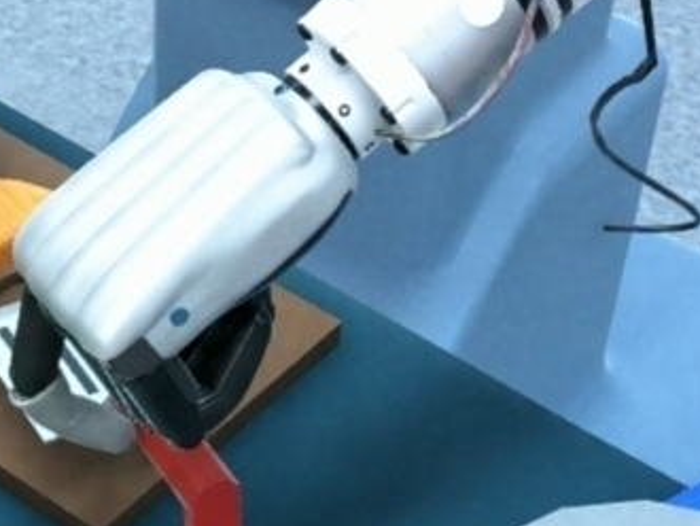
The camera is separated from point x=531, y=444 by 0.848 metres.
Behind point x=206, y=285, at a greater camera distance, sits point x=357, y=342, by 0.262 metres.
Between point x=196, y=259 and point x=690, y=191, the one that comes first in depth is point x=196, y=259.
